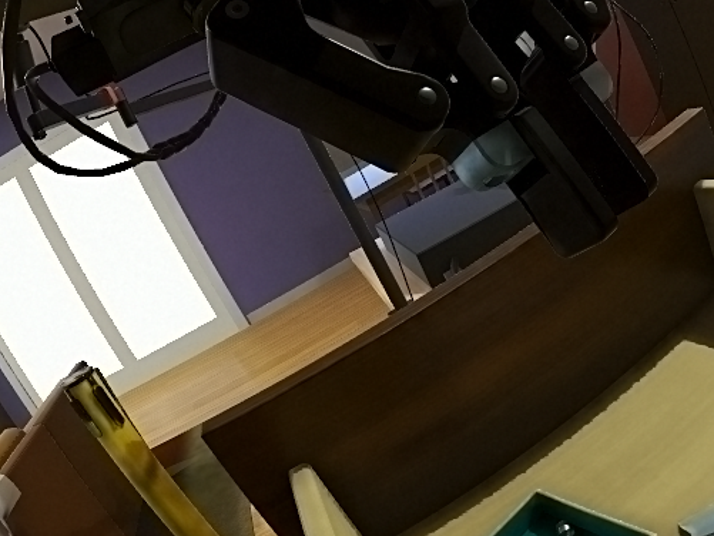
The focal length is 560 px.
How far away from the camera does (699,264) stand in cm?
31.7

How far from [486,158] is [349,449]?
0.194 m

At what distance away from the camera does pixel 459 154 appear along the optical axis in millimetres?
133

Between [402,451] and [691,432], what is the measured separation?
0.150 meters

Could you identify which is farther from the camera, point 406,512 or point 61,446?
point 61,446

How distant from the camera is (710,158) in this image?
308mm

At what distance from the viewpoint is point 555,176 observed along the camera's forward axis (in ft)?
0.416

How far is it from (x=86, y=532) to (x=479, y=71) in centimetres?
192.5

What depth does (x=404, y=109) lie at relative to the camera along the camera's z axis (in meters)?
0.116

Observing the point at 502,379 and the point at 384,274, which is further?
the point at 384,274

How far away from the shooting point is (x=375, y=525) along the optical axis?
0.288 meters

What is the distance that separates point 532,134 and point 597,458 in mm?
213

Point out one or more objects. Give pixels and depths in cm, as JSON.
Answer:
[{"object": "yellow stanchion post", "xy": [100, 412], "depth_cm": 82.0}]

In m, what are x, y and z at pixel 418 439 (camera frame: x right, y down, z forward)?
(0.032, 0.090, 0.284)

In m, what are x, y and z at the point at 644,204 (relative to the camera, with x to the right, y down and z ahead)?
(0.169, -0.032, 0.298)

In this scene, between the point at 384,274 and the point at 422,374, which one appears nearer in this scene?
the point at 422,374

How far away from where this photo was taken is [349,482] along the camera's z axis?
0.279m

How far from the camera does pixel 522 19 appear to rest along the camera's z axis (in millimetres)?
133
